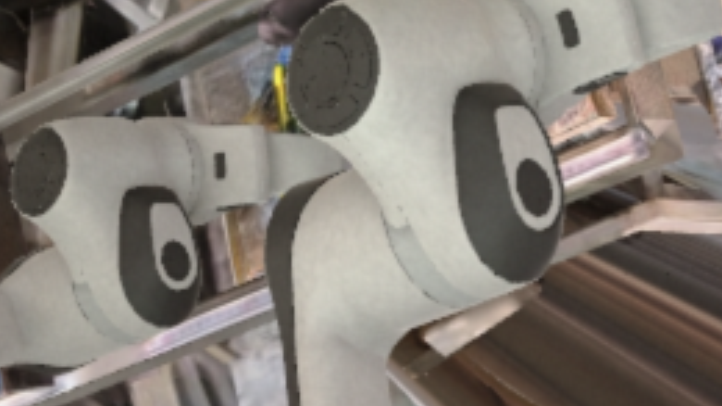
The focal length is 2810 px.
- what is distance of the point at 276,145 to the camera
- 2.24m
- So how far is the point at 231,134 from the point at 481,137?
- 0.74m
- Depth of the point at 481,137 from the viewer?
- 1.50m
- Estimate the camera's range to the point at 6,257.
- 2.47m
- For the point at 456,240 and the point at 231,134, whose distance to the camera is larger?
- the point at 231,134
